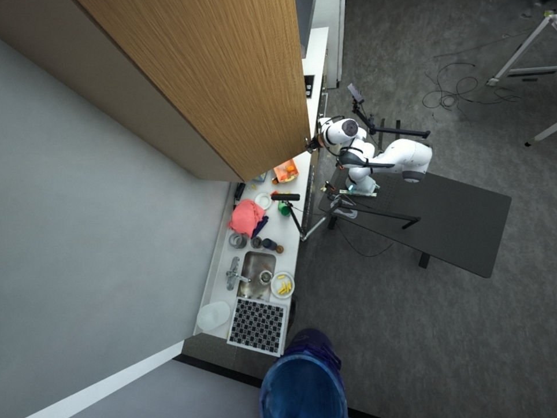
(1) In terms of depth, which comes first from the camera: the white plastic container at pixel (205,316) or pixel (88,266)?
Solution: pixel (88,266)
(2) Estimate the camera's range to the white plate at pixel (276,284). [cm] Roughly is fine. Spell it out.
Solution: one hundred forty-eight centimetres
(3) Which is further into the scene, the pink cloth at pixel (242,215) or pixel (192,184)?
Solution: the pink cloth at pixel (242,215)
(4) How far is the pink cloth at pixel (242,215) to the white plate at pixel (276,284) in cm? Roughly is fine. Spell it out.
Solution: sixty centimetres
(5) Estimate depth: pixel (303,405). [cm] Roughly is fine. Spell it out.
Solution: one hundred sixty centimetres
(6) Please tell me the depth of pixel (210,132) as seen from the camera. [cm] Roughly is fine. Spell it out.
Solution: seventy-nine centimetres
(7) So how far away from us is pixel (66,119) in this picture in cm? Roughly is fine. Spell it out.
Solution: sixty-seven centimetres
